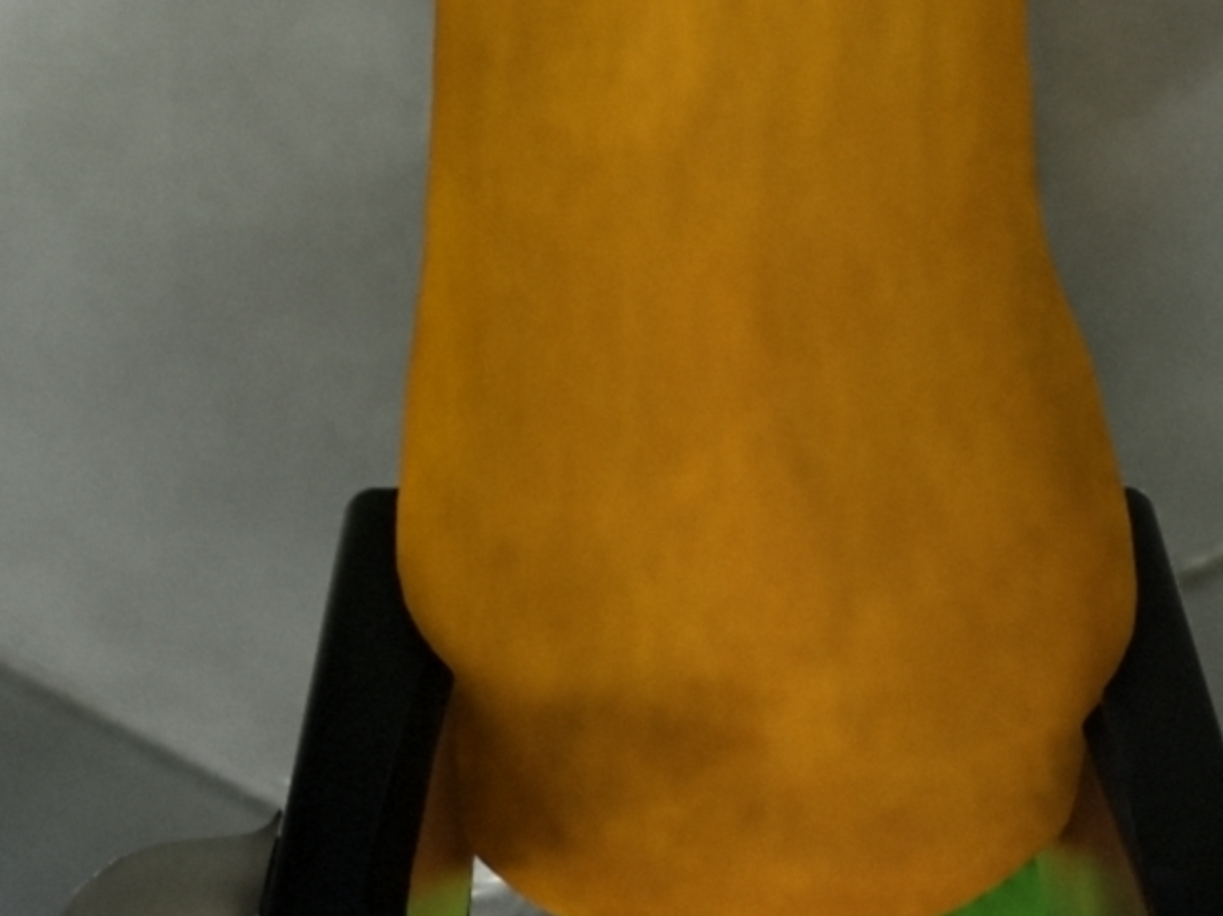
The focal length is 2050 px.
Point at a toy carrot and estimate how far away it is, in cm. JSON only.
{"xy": [802, 187], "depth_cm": 8.8}
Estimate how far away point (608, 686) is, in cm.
10.5
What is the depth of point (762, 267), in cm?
8.9
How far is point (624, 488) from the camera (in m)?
0.10
